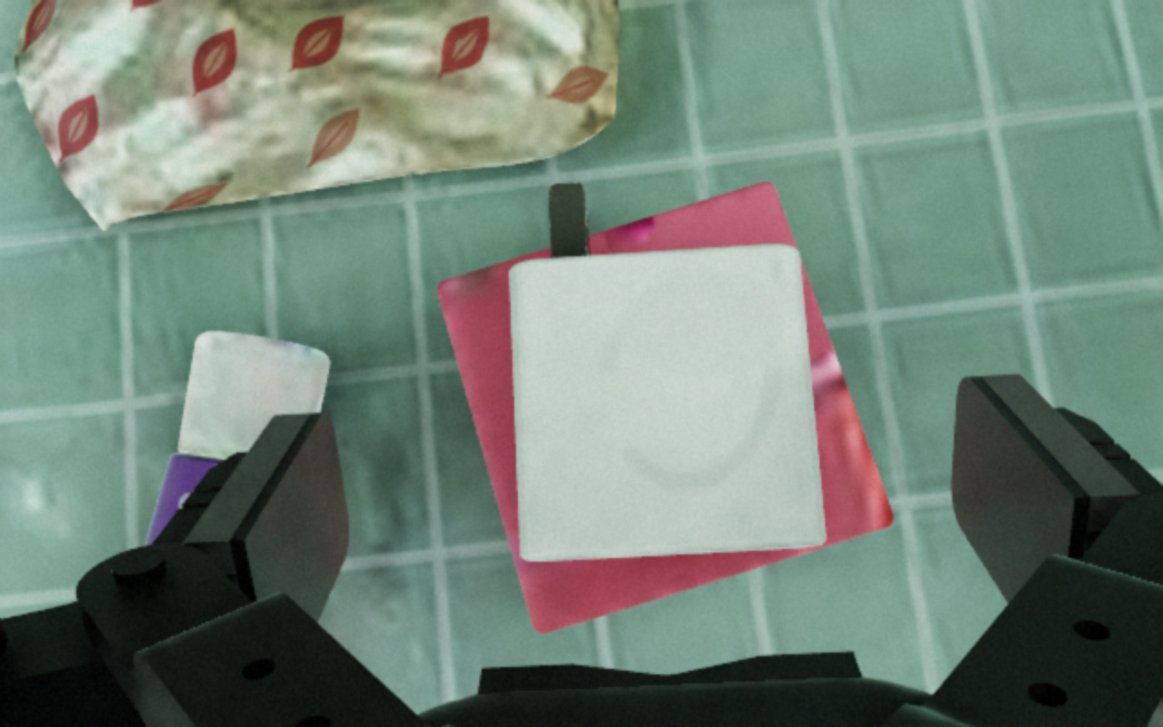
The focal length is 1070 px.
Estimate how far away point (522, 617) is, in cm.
26.7
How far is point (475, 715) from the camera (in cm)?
8.3
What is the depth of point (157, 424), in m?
0.282
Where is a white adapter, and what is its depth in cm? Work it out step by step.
Position in the image: (613, 386)
Edge pixels: (658, 250), (673, 553)
Apparent size = sqrt((673 - 658)^2 + (553 - 250)^2) = 303 px
Real size: about 5.0 cm
Depth = focal length * real size / apparent size = 1070 * 5.0 / 303 = 17.7 cm
